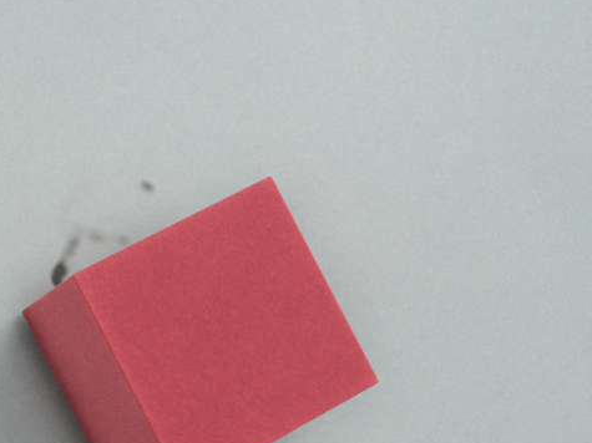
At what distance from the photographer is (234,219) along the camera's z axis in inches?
15.48

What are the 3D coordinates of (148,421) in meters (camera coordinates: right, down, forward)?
(-0.030, 0.041, 0.378)

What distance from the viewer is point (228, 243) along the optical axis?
15.42 inches

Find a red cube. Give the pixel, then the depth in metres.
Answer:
(234, 320), 0.389 metres

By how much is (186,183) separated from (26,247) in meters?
0.043

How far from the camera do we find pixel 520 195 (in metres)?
0.476

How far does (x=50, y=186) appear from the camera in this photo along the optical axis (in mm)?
433

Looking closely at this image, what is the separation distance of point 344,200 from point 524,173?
5.1 cm

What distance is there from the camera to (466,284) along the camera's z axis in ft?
1.527

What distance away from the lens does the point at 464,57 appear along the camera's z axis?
18.83 inches

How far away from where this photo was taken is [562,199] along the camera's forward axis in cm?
48.0

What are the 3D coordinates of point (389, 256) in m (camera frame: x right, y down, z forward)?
(0.023, 0.009, 0.460)

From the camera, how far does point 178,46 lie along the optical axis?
45.1cm

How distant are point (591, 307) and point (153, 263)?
0.459 ft
